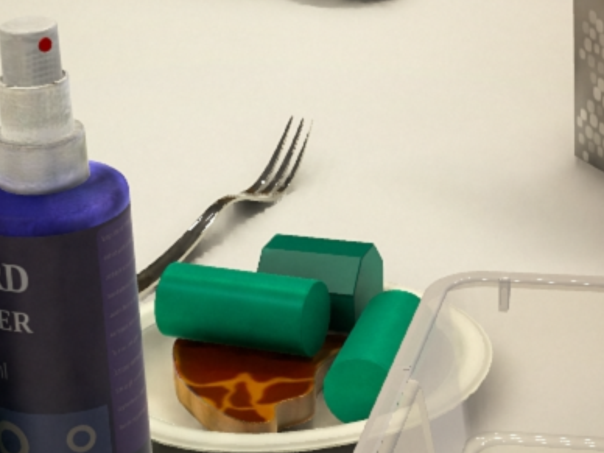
Q: How far into the scene is the purple spray bottle located at x=73, y=309, counting from the camera, in m?
A: 0.698 m
Q: Tell me how far it is between the silver fork located at x=200, y=231 and the green cylinder located at x=248, y=315. (in m)
A: 0.144 m
Q: Could you estimate how far point x=385, y=277 is from the camera, in m?
A: 0.976 m
Q: The silver fork located at x=200, y=231 closer than the green cylinder located at x=248, y=315? Answer yes or no.
A: No
